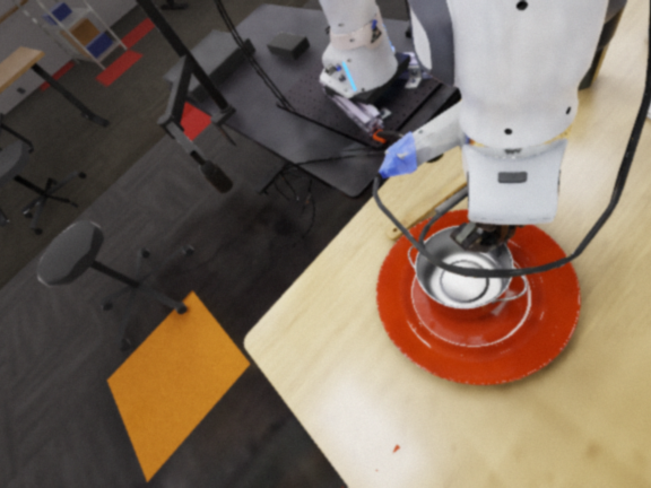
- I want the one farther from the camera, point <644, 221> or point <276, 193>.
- Point <276, 193>.
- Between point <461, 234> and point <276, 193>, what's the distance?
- 1.712 meters.
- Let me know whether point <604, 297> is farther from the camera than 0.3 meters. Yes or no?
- Yes.
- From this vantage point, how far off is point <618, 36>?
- 0.600 meters.
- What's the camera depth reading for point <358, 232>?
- 0.611 meters.
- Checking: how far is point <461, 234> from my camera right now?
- 0.385 meters.
